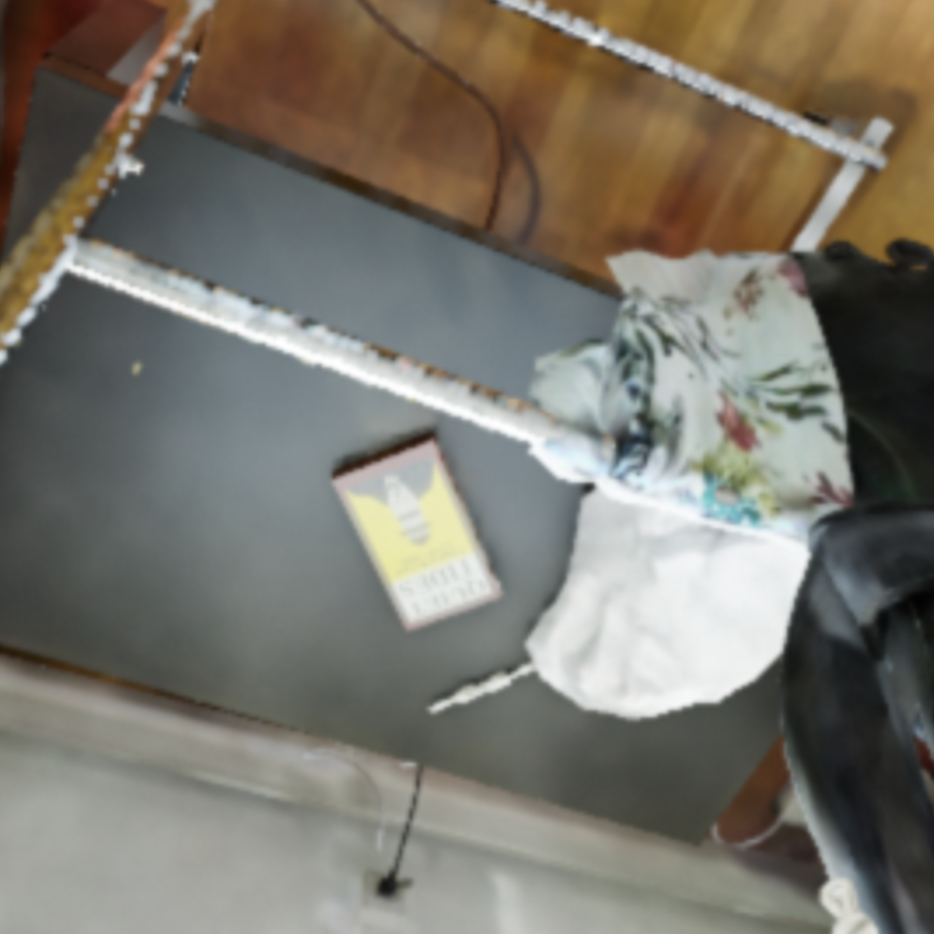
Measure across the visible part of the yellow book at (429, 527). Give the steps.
True span ≈ 10.7 cm
Endpoints: (367, 554), (468, 511)
Apparent span = √((468 − 367)² + (554 − 511)²) = 110 px
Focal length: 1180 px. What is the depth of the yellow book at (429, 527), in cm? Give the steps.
Depth = focal length × true span ÷ apparent span = 1180 × 10.7 ÷ 110 = 114.8 cm
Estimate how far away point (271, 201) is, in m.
0.97
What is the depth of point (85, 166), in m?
0.64
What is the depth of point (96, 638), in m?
1.23
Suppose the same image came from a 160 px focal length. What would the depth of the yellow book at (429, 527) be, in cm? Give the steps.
Depth = focal length × true span ÷ apparent span = 160 × 10.7 ÷ 110 = 15.6 cm
